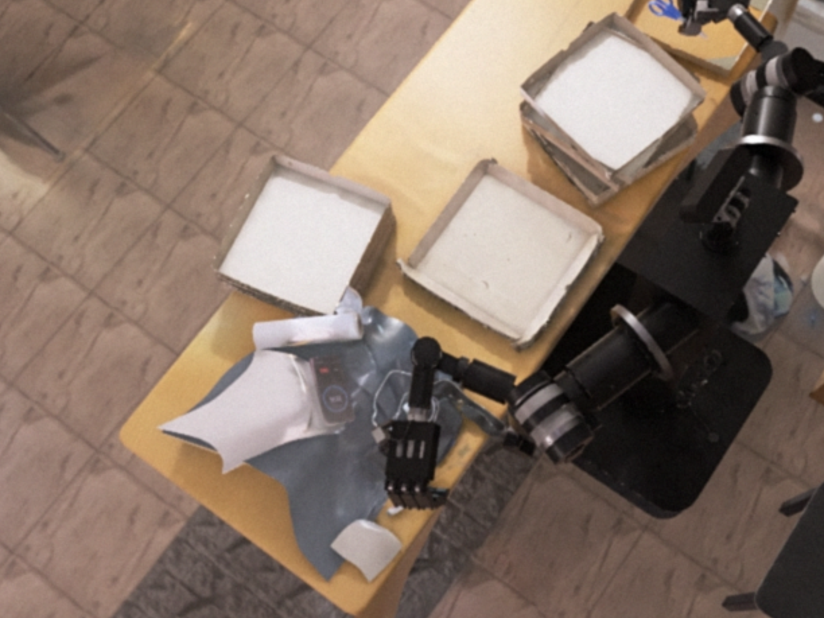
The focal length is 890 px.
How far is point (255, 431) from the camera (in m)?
2.03
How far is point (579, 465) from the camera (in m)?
2.71
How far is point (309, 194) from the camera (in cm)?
228.9
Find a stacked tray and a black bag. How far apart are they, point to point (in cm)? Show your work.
Stacked tray: at (315, 212), depth ≈ 227.4 cm
Black bag: at (450, 419), depth ≈ 217.1 cm
Difference across the image ≈ 62.8 cm
Depth difference = 227.4 − 217.1 = 10.3 cm
Distance = √(difference across the image² + depth difference²) = √(62.8² + 10.3²) = 63.6 cm
